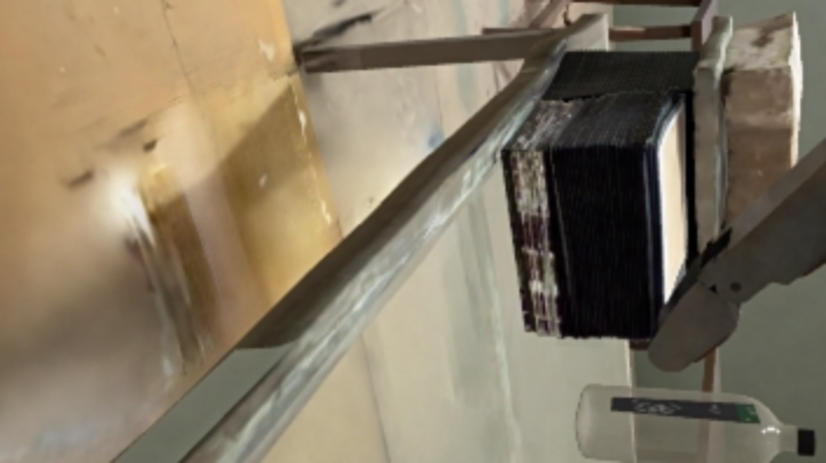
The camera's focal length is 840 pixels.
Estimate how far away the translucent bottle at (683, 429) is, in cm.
85.5
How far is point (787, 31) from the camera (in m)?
0.709
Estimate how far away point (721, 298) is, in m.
0.380
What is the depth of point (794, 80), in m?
0.650
